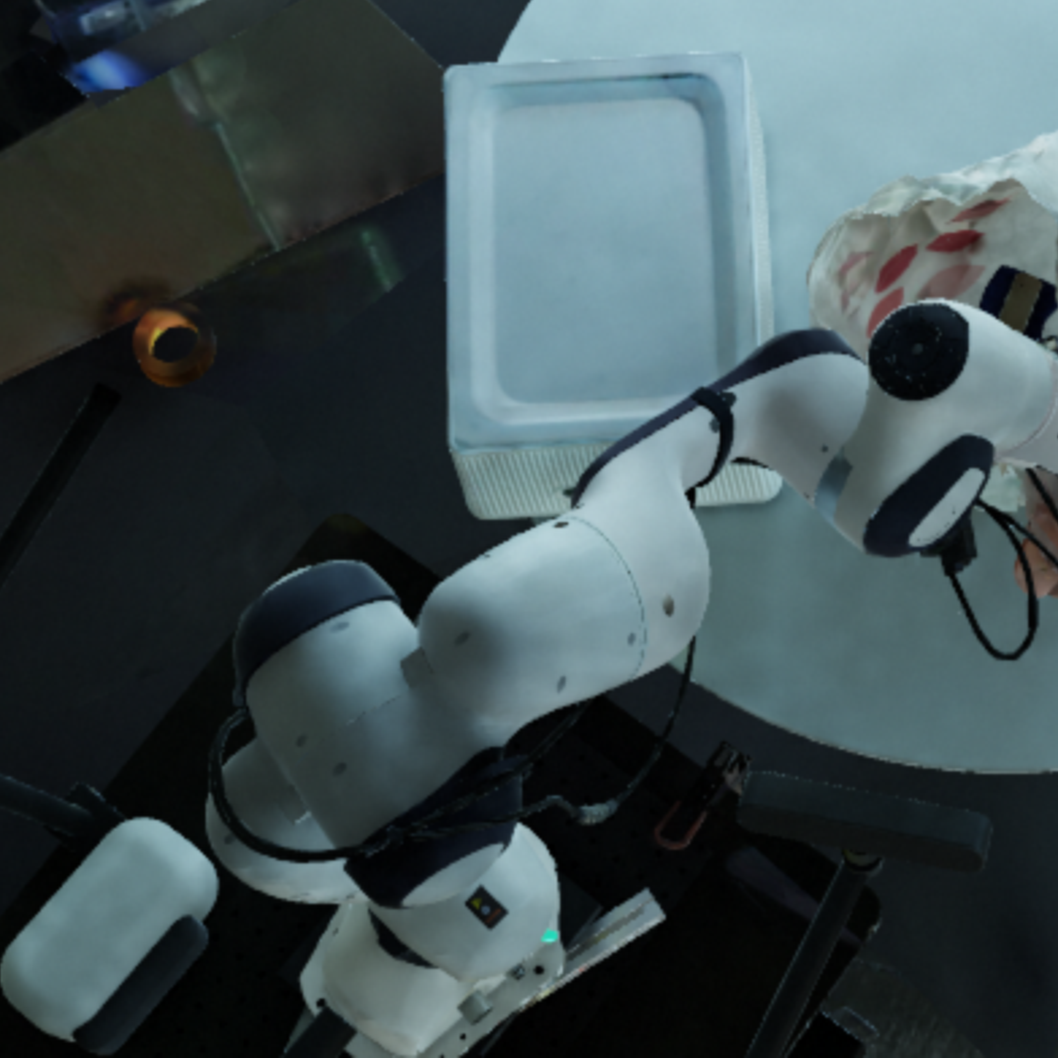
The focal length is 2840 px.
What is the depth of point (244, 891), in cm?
237.1
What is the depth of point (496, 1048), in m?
2.328
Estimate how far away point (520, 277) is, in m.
2.416
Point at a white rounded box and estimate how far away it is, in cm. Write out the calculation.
Location: (144, 932)
Edges: (37, 1027), (192, 847)
Apparent size = √((192 − 37)² + (1027 − 847)²) = 238 px
Physical size ≈ 18.1 cm
Distance = focal length × physical size / apparent size = 2840 × 18.1 / 238 = 216.0 cm
